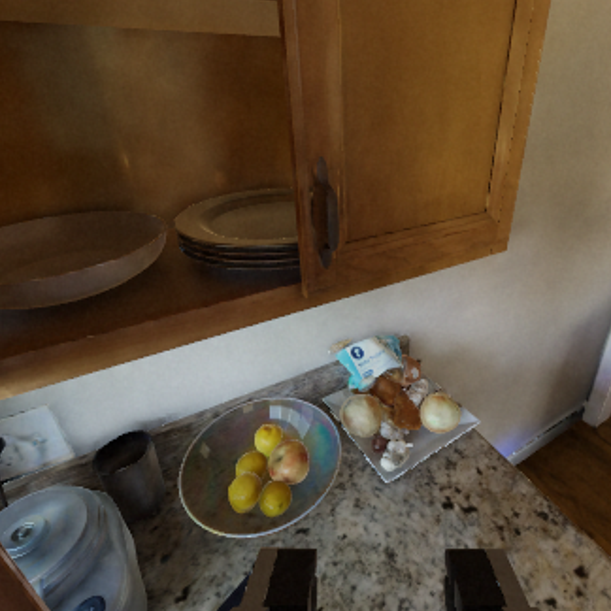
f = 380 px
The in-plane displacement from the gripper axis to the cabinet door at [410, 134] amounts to 5.2 centimetres right and 20.3 centimetres up.
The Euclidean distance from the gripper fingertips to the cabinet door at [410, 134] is 42.7 centimetres.
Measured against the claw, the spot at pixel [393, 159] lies right.
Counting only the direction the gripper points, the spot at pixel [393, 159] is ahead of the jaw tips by 37.0 centimetres.
